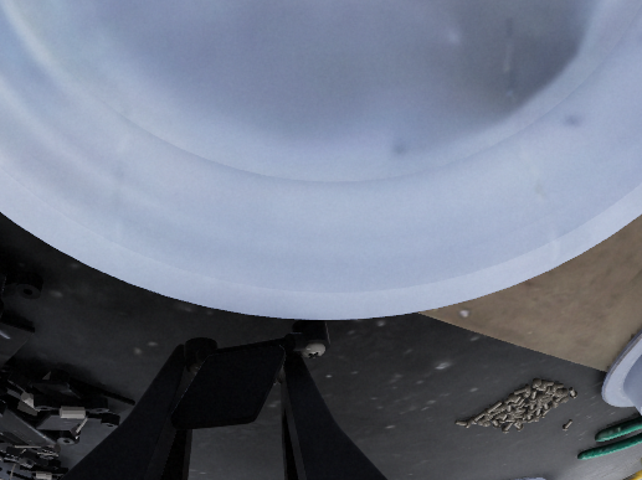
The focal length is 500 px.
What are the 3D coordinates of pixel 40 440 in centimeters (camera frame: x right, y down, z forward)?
(-13.1, 10.4, 20.6)

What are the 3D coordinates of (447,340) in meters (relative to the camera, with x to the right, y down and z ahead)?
(0.049, 0.039, 0.187)

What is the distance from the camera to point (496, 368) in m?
0.212

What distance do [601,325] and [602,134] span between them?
0.126 meters

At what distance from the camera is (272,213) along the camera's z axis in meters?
0.107

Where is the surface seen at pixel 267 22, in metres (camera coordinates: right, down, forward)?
(-0.009, -0.040, 0.086)

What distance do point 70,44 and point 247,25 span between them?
36 mm

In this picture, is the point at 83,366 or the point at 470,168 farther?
the point at 83,366

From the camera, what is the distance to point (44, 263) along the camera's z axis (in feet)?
0.455

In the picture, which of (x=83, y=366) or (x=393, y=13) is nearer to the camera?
(x=393, y=13)

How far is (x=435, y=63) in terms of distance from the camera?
96 mm

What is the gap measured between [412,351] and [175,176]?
0.411ft

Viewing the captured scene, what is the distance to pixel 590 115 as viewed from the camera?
98mm

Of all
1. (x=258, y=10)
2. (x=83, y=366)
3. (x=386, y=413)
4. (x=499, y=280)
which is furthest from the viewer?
(x=386, y=413)

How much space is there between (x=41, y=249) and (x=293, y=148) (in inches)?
3.35

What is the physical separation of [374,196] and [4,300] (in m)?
0.133

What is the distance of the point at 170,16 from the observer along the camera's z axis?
0.083 meters

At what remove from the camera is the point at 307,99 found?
10.0 cm

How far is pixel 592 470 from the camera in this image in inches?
17.49

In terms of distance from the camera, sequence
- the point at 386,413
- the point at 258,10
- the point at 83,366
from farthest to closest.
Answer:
1. the point at 386,413
2. the point at 83,366
3. the point at 258,10

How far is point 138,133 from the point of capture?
97 mm

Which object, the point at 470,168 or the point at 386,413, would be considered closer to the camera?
the point at 470,168

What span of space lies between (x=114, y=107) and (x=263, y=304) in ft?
0.169
